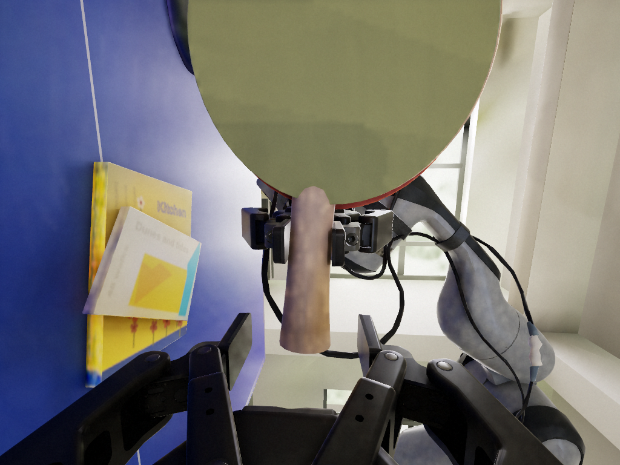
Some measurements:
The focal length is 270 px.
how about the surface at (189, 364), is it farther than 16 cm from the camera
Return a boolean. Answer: False
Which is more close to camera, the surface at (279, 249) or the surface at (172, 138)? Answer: The surface at (279, 249)
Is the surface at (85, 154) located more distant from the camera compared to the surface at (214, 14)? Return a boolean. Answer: True
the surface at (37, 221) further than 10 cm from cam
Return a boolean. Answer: True
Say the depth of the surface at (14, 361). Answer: 23.9 cm
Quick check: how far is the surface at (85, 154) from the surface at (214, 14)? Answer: 27.6 cm
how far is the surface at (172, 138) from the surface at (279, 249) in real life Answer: 43.5 cm
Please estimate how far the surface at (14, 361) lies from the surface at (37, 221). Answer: 12.8 cm
